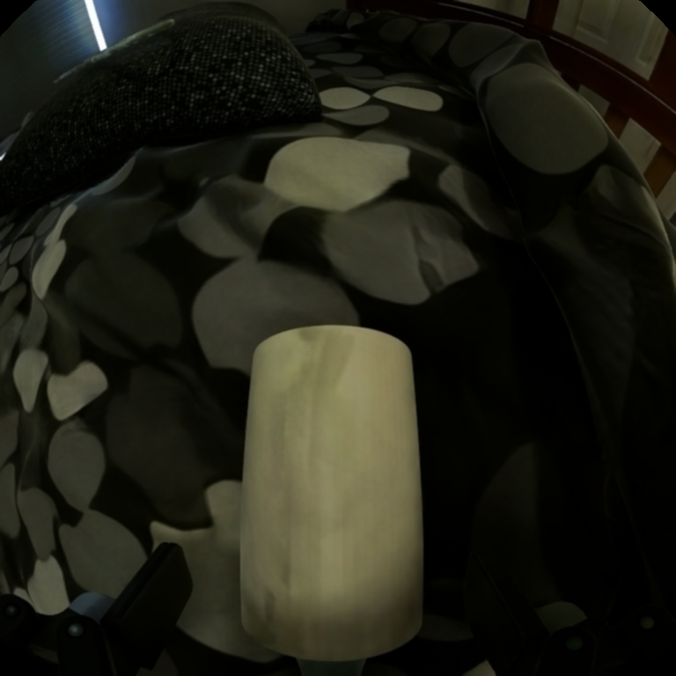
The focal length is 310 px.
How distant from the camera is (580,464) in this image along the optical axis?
11.0 cm

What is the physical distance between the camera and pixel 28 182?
18.9 cm

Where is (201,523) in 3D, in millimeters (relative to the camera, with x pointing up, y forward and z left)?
(-74, 101, 55)

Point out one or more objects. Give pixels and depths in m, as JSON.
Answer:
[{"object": "black speckled pillow", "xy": [236, 78], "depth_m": 0.180}]

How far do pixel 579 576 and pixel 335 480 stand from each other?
0.419 ft

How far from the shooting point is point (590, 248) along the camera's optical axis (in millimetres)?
94

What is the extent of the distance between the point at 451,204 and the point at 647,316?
13.9 centimetres

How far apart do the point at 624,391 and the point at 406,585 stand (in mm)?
84

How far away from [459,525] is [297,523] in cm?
7.0

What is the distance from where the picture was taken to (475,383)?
0.437 ft

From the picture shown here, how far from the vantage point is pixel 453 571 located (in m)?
0.093

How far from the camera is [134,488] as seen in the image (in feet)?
0.342

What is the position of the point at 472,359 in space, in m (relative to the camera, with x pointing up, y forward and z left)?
(-0.010, 0.133, -0.061)

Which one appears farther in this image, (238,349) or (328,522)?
(238,349)

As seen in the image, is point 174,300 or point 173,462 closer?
point 173,462

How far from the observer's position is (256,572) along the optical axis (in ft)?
0.225

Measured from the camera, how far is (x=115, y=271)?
0.148 metres

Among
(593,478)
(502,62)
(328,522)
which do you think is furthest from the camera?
(502,62)
